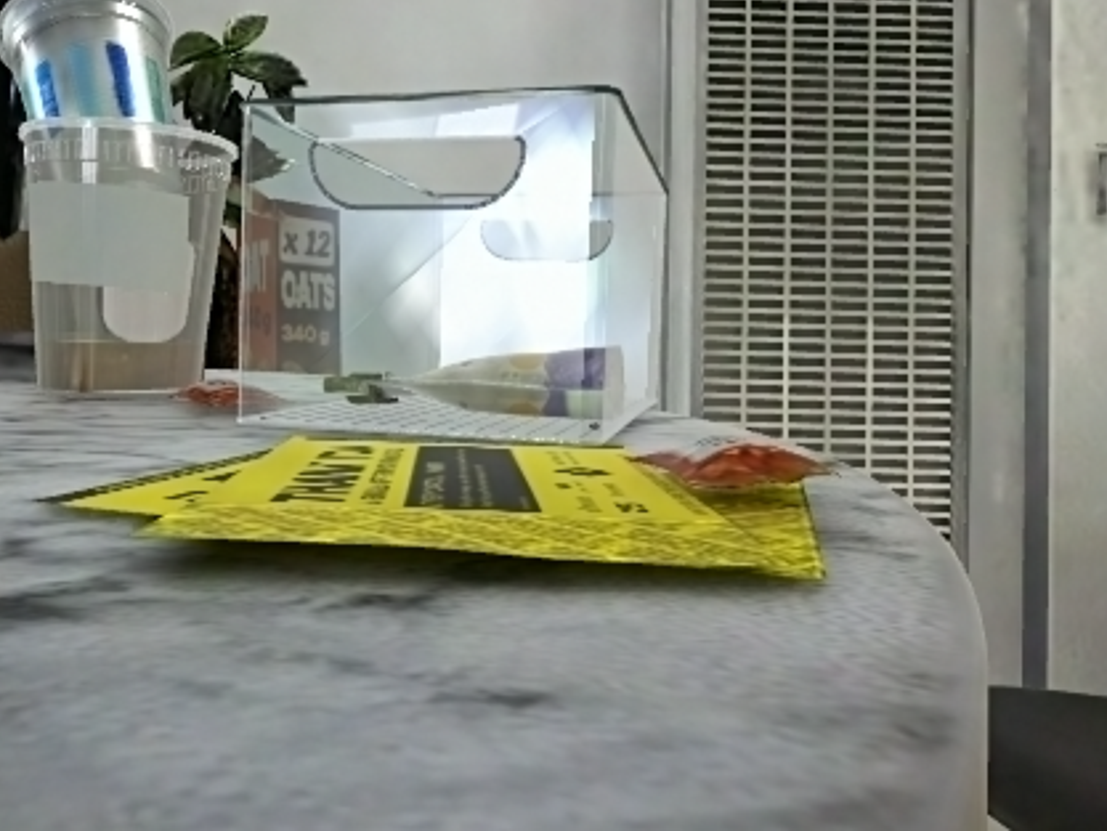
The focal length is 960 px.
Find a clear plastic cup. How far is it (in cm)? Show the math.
Position in the image: (126, 245)
Edges: (128, 119), (128, 398)
Span in pixels = 398 - 119 = 279 px
Physical span ~ 14.1 cm
Distance = focal length * physical span / span in pixels = 960 * 14.1 / 279 = 48.5 cm
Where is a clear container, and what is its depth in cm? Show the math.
Position in the image: (359, 256)
Edges: (451, 437), (454, 90)
Span in pixels = sqrt((454 - 451)**2 + (437 - 90)**2) = 347 px
Physical span ~ 12.6 cm
Distance = focal length * physical span / span in pixels = 960 * 12.6 / 347 = 34.9 cm
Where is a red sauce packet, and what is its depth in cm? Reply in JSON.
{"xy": [694, 457], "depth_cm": 23.1}
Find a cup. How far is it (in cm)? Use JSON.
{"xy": [112, 62], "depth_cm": 51.2}
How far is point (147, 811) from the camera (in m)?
0.077
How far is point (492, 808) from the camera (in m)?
0.079
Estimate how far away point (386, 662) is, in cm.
11.3
